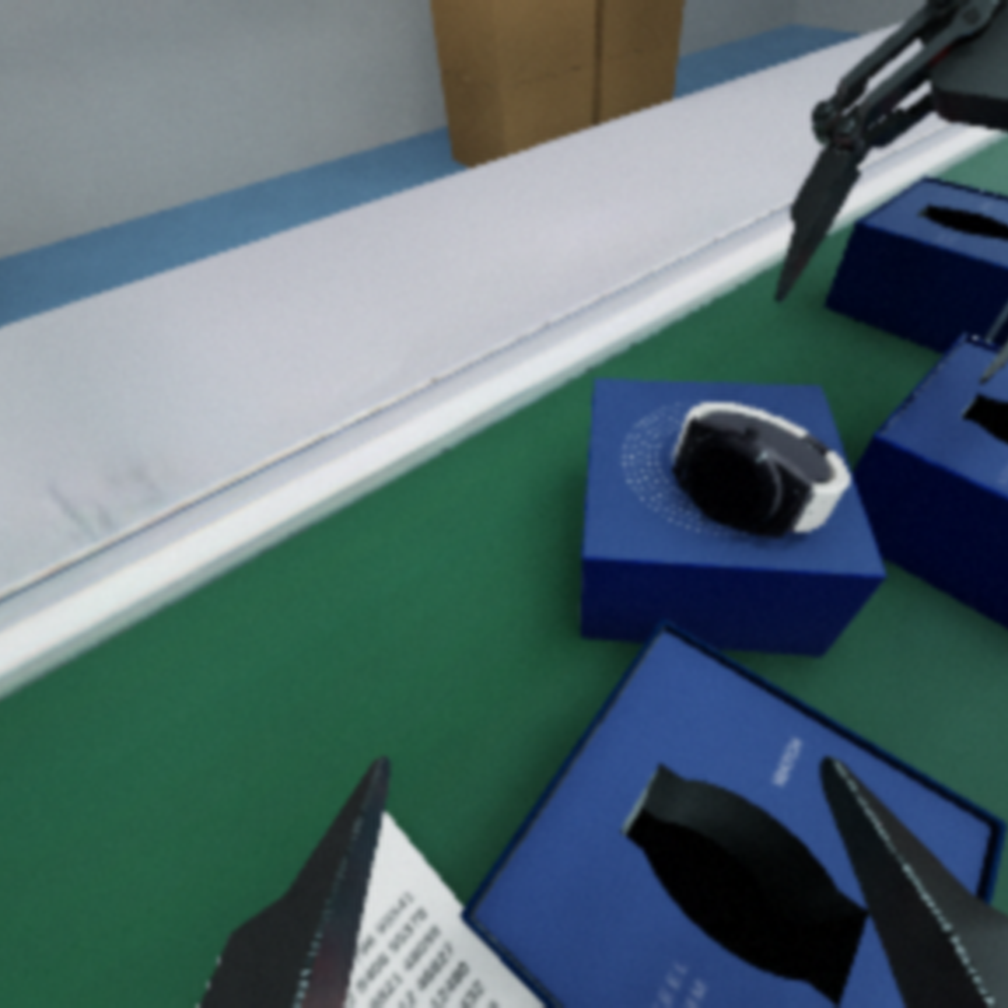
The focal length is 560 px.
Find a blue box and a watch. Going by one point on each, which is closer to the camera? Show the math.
Blue box: at (960, 460), depth ≈ 27.4 cm
Watch: at (789, 474), depth ≈ 21.6 cm
Comparison: 21.6 < 27.4
Closer: watch
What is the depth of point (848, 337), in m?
0.463
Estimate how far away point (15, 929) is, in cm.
22.8
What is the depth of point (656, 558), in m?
0.239
